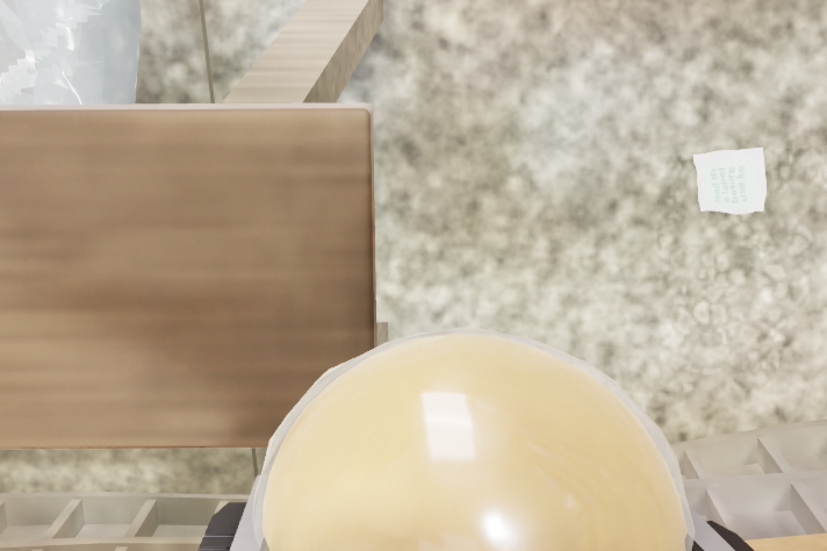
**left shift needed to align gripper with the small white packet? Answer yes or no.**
no

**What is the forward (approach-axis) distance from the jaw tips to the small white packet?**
381 mm

